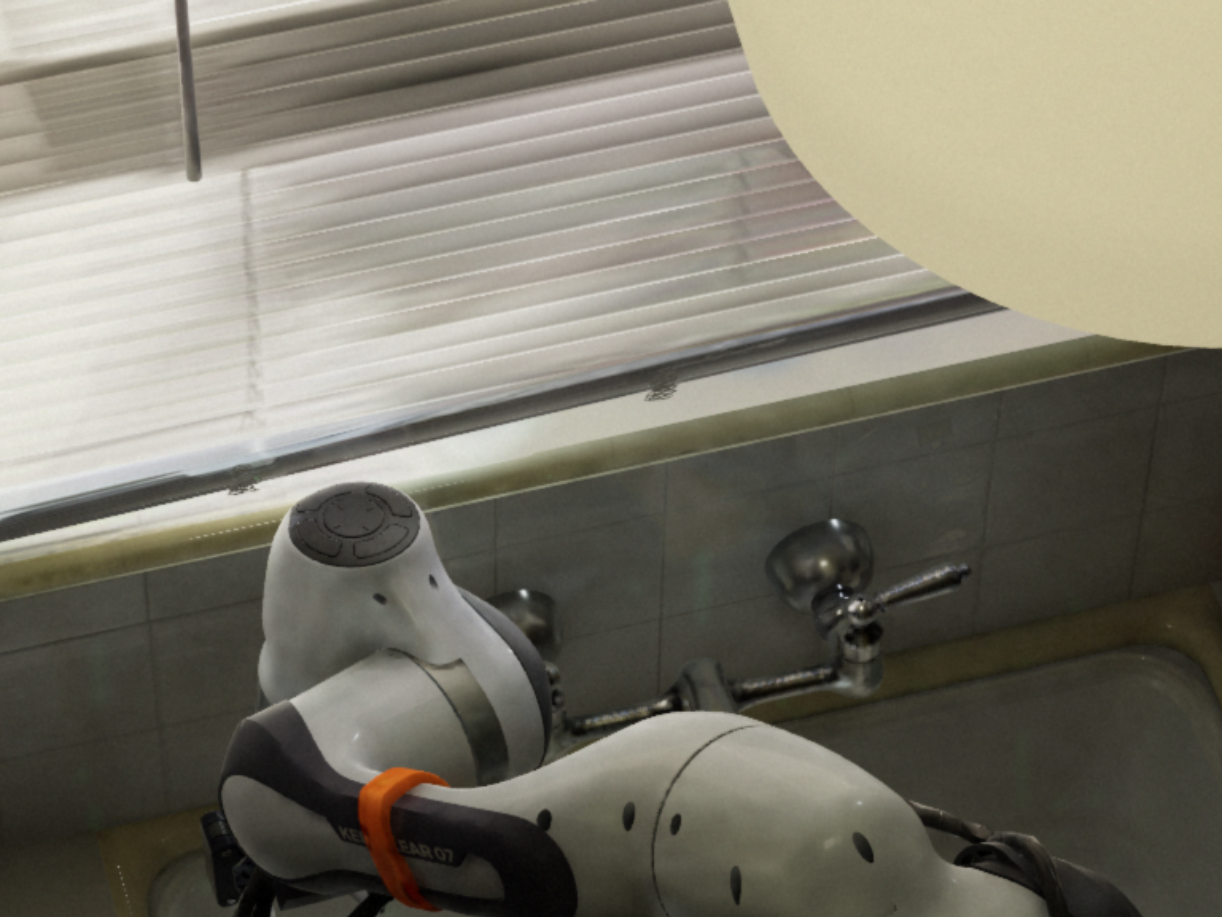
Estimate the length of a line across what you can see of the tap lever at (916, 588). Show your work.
Real size ≈ 8.4 cm
Edges: (844, 614), (970, 570)
Apparent size = √((970 − 844)² + (614 − 570)²) = 133 px
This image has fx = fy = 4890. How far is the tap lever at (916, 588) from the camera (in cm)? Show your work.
Distance = focal length × real size / apparent size = 4890 × 8.4 / 133 = 308.8 cm
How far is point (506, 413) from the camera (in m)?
2.932
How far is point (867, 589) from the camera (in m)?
3.095
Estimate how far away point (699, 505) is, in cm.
303.4
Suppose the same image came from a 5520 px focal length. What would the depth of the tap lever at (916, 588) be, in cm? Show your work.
Distance = focal length × real size / apparent size = 5520 × 8.4 / 133 = 348.6 cm
